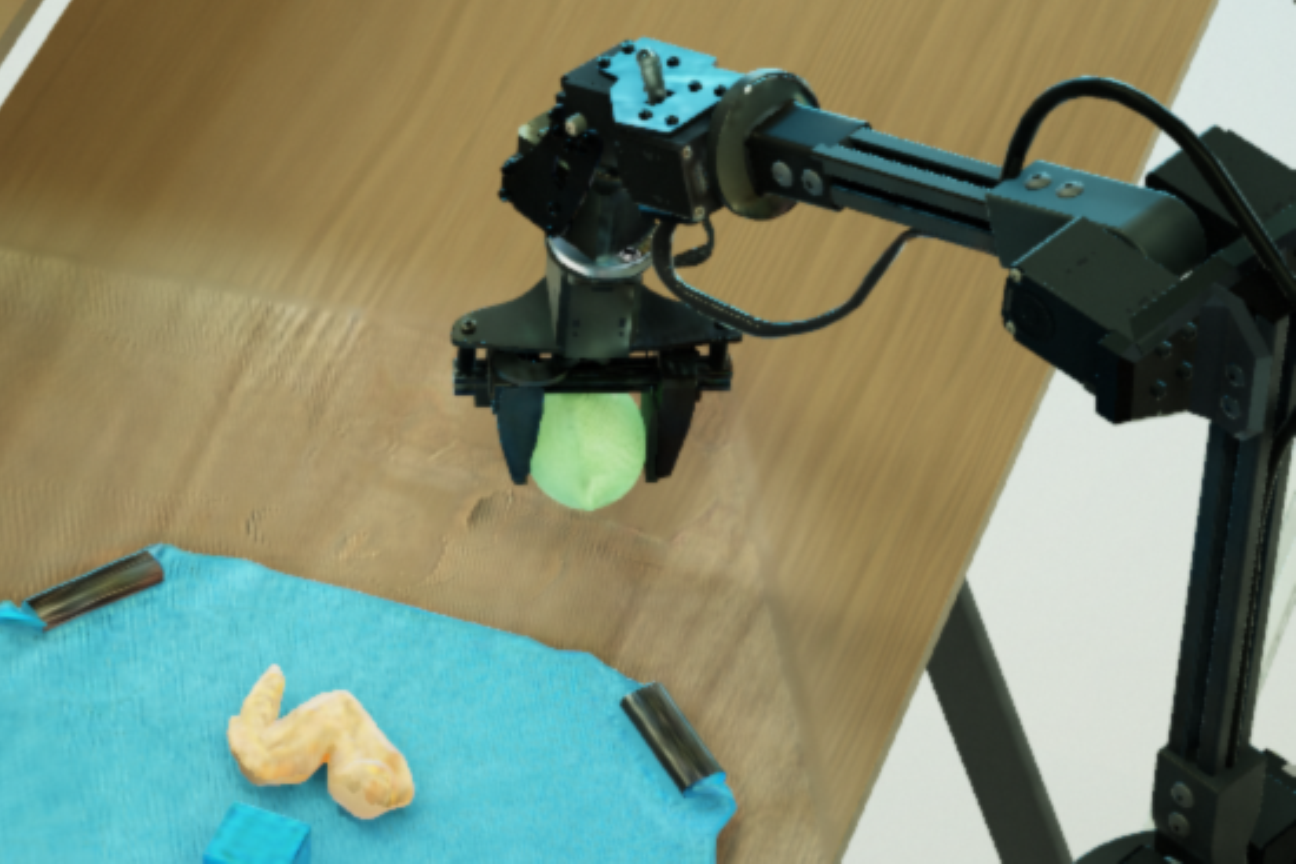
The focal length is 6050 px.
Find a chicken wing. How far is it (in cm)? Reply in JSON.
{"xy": [368, 754], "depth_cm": 211.2}
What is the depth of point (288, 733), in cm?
211.9
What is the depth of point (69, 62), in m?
2.402
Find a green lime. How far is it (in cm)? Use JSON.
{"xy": [602, 467], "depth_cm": 213.9}
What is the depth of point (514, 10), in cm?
243.8
